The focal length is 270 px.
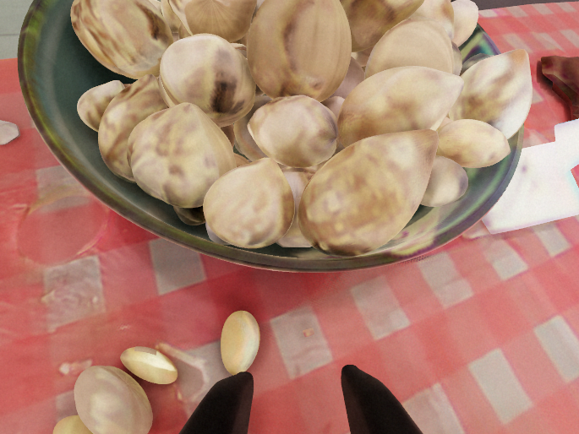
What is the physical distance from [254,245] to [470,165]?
4.22 inches

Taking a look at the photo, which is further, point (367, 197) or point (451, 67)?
point (451, 67)

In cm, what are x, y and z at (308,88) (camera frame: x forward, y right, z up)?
(11.6, 0.8, 5.5)

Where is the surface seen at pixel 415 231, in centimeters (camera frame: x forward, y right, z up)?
(13.8, 6.6, -0.8)

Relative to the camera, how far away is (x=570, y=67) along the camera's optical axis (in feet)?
1.047

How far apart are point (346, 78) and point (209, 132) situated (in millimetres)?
86

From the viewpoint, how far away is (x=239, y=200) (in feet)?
0.307

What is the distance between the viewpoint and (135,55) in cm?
14.5

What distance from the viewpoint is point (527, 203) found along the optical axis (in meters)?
0.212

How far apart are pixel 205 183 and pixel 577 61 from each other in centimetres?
48.9

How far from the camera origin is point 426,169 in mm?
91

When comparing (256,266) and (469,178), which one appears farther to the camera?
(469,178)

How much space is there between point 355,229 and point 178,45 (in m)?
0.106

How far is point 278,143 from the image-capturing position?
117mm

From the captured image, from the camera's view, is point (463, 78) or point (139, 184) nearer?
point (139, 184)

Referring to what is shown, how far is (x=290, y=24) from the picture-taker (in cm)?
10.4

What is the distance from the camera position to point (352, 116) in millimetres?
108
